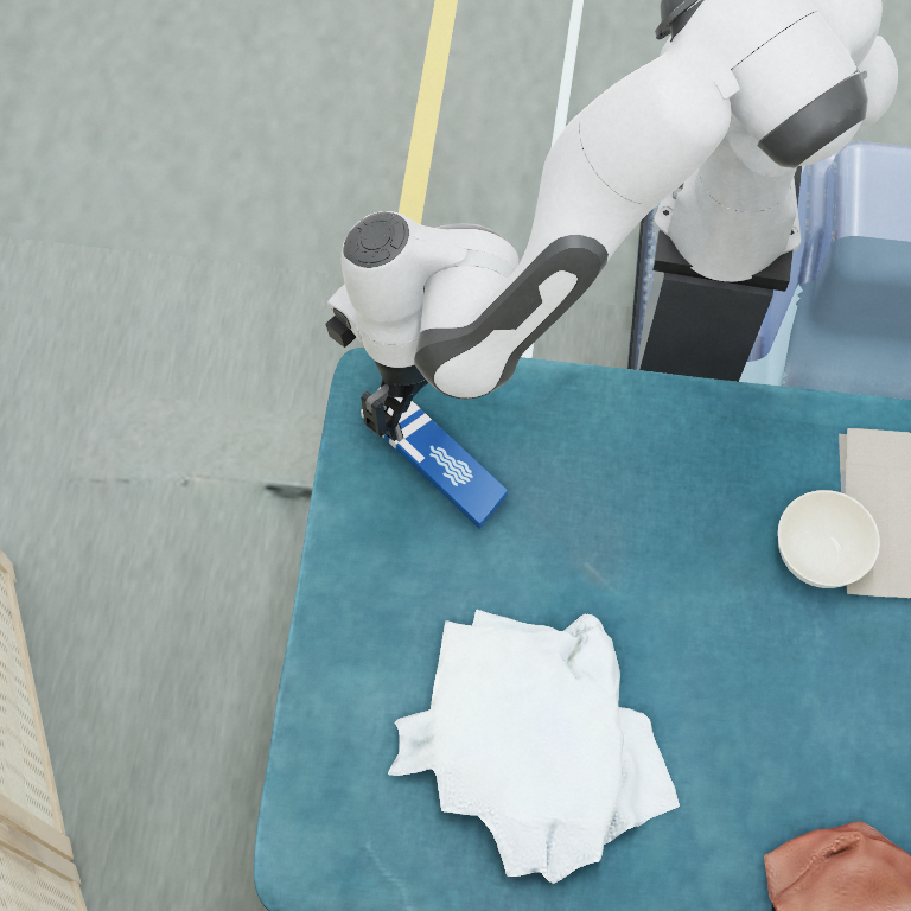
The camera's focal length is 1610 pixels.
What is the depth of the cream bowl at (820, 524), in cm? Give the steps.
Physical size ~ 11.5 cm
Opposite edges: (778, 539), (879, 539)
Size in pixels = 879 - 778 = 101 px
Depth = focal length * physical size / size in pixels = 1610 * 11.5 / 101 = 183.3 cm
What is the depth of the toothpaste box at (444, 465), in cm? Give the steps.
Physical size ~ 5.7 cm
Opposite edges: (430, 481), (462, 447)
Size in pixels = sqrt((462 - 430)**2 + (481 - 447)**2) = 47 px
Depth = focal length * physical size / size in pixels = 1610 * 5.7 / 47 = 195.3 cm
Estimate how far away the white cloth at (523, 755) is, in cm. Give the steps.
Physical size ~ 30.2 cm
Opposite edges: (460, 624), (577, 868)
Size in pixels = sqrt((577 - 460)**2 + (868 - 624)**2) = 271 px
Depth = focal length * physical size / size in pixels = 1610 * 30.2 / 271 = 179.4 cm
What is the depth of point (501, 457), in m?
1.951
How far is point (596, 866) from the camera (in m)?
1.764
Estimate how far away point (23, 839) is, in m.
2.124
